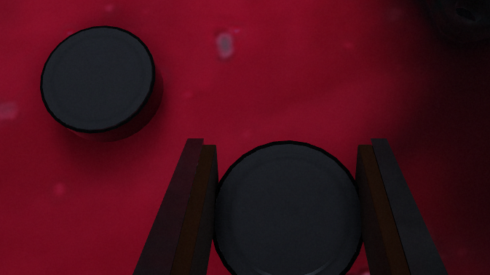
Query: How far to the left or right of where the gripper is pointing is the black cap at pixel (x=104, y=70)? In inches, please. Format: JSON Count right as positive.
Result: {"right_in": -2.2}
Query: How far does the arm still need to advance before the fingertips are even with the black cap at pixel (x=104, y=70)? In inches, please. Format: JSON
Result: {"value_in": 1.6}
